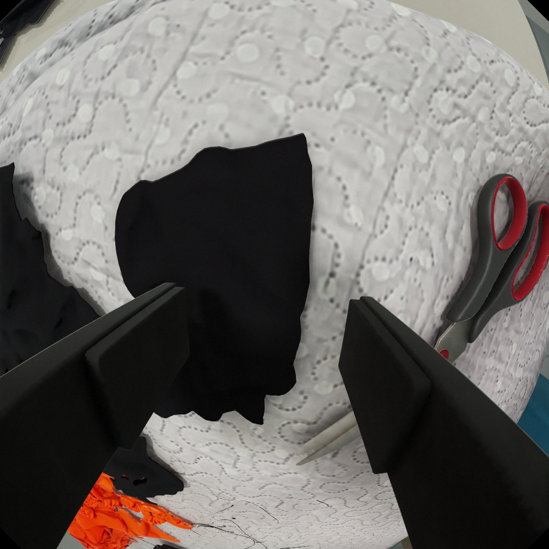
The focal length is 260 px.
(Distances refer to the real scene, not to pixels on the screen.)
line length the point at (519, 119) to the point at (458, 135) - 4.9 centimeters.
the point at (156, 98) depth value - 8.3 centimeters.
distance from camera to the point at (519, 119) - 7.7 centimeters.
